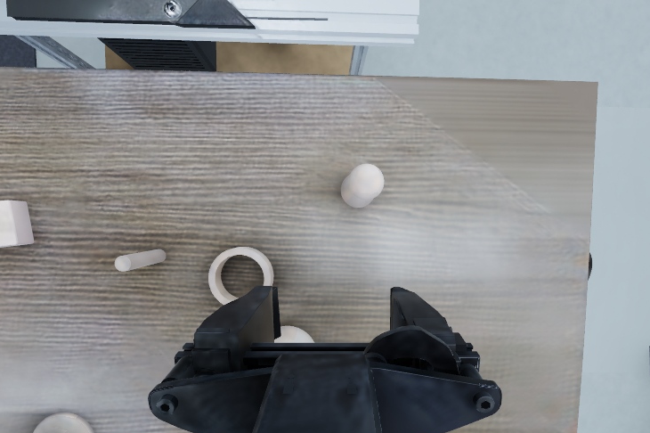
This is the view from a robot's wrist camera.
1. Relative to the gripper's current aim, how far over and up or down is the thin wooden dowel at column 124, row 265? Round it. Say it as you would aloud.
Left: twelve centimetres / up: one centimetre
2. Should the TCP slide left or right to align with the wooden ring?
Left
3. To grab the spot at pixel column 69, row 210, do I steer left or right?
Left
